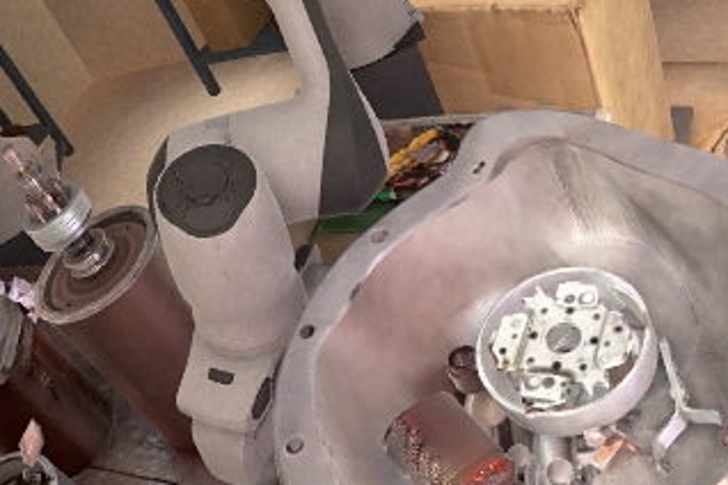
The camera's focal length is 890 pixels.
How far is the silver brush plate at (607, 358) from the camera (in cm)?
59.8
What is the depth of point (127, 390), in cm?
75.8
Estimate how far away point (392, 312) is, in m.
0.644
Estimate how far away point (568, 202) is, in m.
0.662
